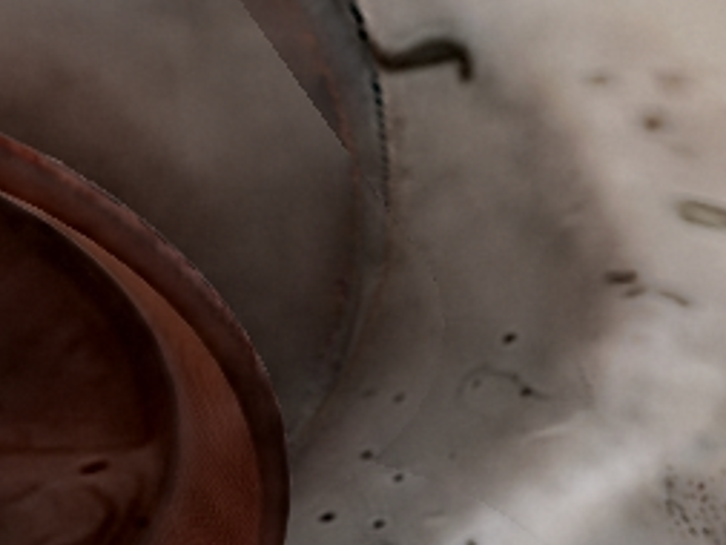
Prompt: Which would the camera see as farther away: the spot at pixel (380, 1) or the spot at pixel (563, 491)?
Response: the spot at pixel (563, 491)

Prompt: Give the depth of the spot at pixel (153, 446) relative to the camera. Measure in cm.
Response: 13.6 cm

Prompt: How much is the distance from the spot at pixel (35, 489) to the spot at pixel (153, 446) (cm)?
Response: 2.2 cm

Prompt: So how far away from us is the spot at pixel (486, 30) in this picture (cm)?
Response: 12.1 cm

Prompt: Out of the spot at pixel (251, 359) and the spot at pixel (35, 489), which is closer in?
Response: the spot at pixel (251, 359)

